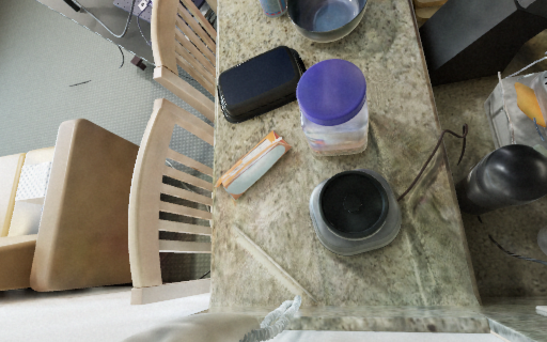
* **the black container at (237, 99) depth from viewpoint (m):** 0.675
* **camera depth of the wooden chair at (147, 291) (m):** 0.588
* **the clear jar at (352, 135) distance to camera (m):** 0.505
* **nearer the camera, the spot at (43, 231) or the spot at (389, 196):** spot at (389, 196)
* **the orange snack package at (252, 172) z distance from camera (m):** 0.610
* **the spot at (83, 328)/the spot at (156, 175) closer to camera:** spot at (83, 328)
